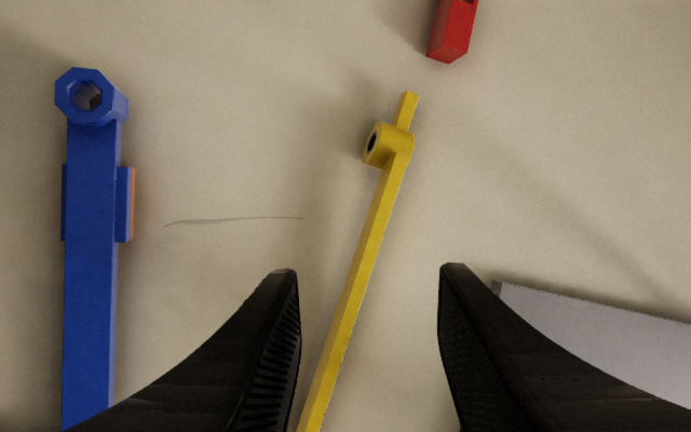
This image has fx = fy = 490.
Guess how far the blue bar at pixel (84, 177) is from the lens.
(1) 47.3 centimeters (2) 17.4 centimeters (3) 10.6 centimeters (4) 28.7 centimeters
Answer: 2
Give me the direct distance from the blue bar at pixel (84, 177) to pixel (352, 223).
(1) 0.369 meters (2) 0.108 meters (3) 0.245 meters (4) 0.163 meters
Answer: 2
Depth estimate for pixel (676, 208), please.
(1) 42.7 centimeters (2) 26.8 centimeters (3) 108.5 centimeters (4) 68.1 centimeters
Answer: 2
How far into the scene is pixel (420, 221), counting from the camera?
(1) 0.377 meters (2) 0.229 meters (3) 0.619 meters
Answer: 2
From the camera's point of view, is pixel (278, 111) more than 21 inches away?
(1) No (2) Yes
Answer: 1
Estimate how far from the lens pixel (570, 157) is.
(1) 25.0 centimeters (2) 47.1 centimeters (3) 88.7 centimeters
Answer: 1
